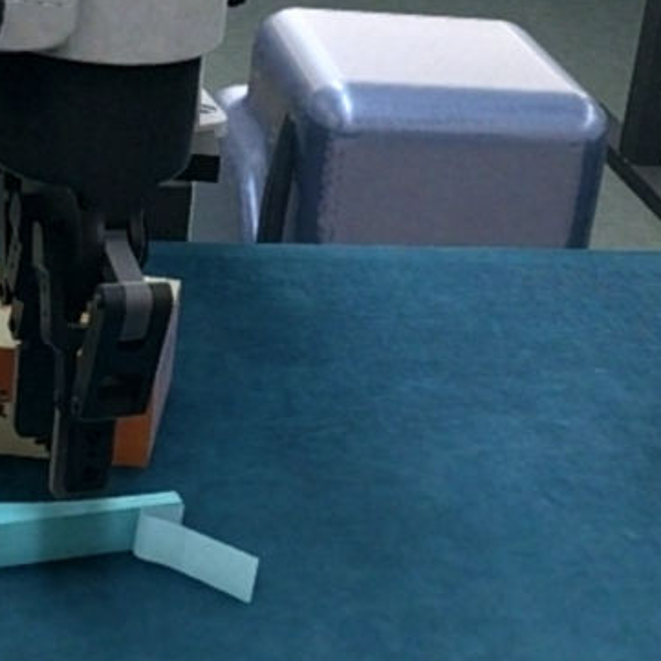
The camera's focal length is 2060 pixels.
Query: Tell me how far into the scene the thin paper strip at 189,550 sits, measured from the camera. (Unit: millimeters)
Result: 797 mm.
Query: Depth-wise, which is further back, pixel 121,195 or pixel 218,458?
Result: Pixel 218,458.
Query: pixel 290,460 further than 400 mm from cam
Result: Yes.
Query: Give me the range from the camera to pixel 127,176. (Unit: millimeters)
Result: 704 mm.
